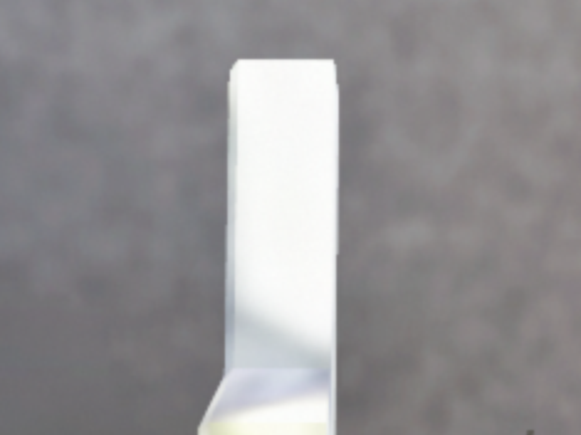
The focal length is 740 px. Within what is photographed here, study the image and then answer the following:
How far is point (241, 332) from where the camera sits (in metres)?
0.083

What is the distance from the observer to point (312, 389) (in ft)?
0.249

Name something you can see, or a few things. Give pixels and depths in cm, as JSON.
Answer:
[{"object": "white clip", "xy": [270, 164], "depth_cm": 8.5}]

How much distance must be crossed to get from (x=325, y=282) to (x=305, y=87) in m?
0.022

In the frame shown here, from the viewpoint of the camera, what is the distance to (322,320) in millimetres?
82

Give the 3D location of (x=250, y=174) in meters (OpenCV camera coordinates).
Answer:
(-0.004, -0.005, 0.085)

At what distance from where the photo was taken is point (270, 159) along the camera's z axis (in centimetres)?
8.5

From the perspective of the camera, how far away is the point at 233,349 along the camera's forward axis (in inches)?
3.27

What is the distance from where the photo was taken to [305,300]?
8.3 centimetres

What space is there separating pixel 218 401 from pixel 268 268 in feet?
0.055

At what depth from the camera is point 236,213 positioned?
0.084m

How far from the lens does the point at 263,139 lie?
85 millimetres

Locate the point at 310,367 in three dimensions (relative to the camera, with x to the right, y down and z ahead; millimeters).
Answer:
(2, 17, 82)
